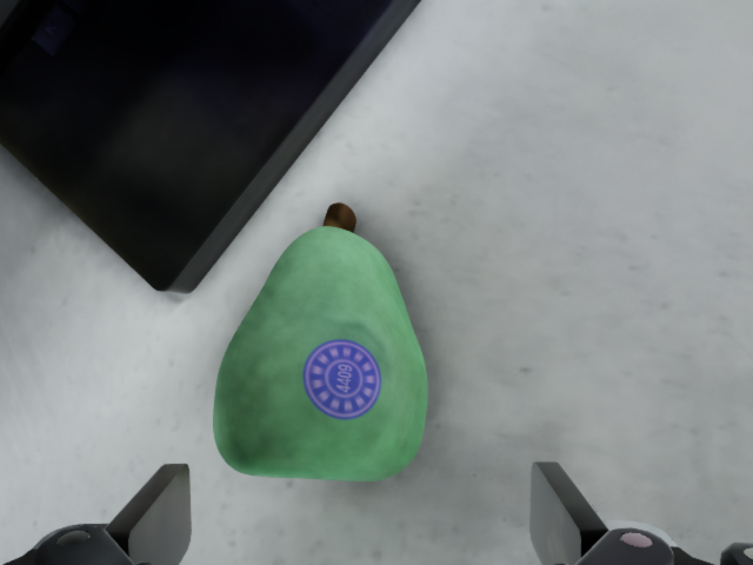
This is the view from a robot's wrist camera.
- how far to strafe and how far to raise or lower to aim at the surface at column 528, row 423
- 54 millimeters right, 4 millimeters up
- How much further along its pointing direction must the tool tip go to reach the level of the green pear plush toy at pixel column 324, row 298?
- approximately 7 millimeters
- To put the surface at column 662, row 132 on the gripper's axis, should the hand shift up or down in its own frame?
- up
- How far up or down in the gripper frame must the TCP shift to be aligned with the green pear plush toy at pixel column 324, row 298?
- 49 millimeters up
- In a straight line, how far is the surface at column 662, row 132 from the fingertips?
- approximately 145 millimeters
